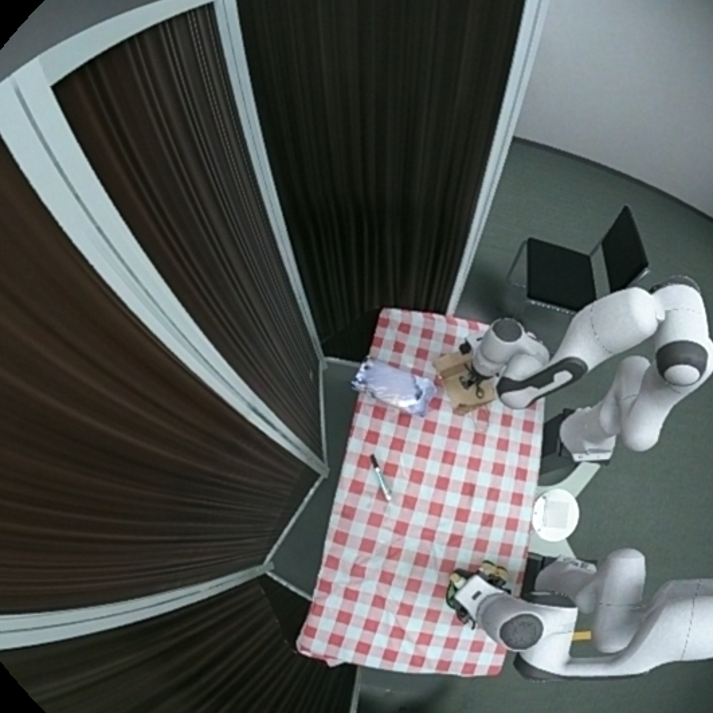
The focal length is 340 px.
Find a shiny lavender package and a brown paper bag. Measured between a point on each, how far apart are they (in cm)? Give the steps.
Shiny lavender package: at (403, 387), depth ≈ 104.9 cm
Brown paper bag: at (445, 367), depth ≈ 112.5 cm
Offset in the image plane ≈ 15.2 cm
Depth offset = 112.5 - 104.9 = 7.6 cm
Total distance = √(offset in the image plane² + depth offset²) = √(15.2² + 7.6²) = 17.0 cm
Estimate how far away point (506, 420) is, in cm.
106.3
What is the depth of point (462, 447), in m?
1.023
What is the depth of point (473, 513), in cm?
93.3
